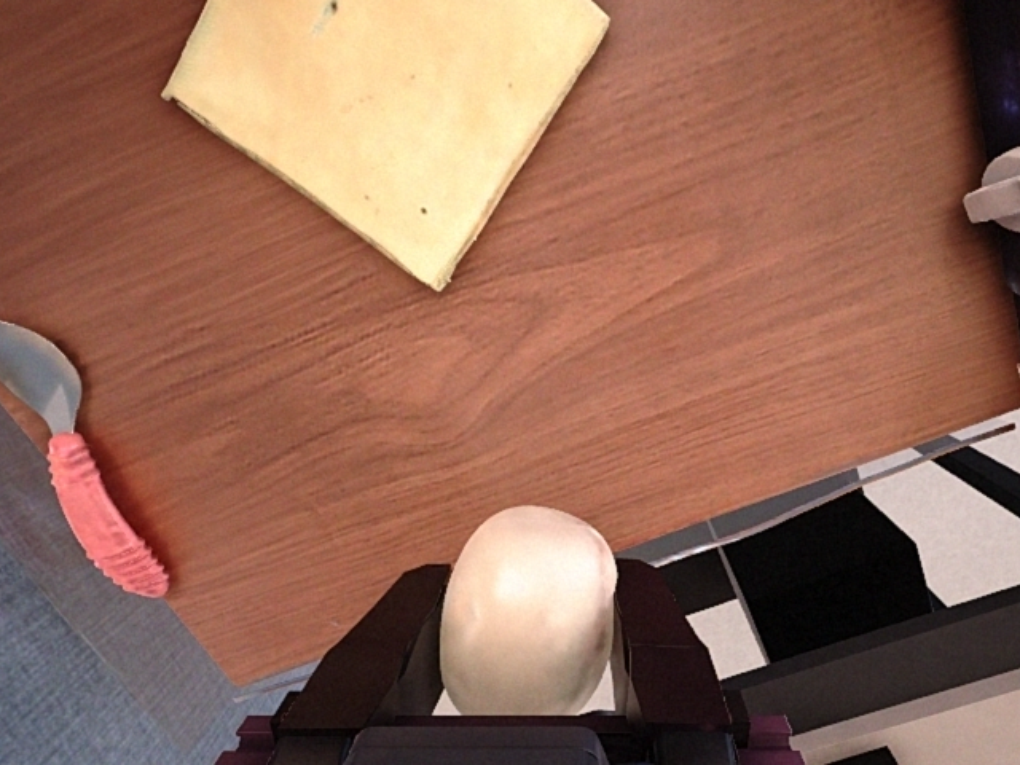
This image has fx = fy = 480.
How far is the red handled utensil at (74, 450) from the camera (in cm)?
19.4
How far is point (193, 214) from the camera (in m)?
0.18
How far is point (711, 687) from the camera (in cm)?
8.5
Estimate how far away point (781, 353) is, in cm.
19.4
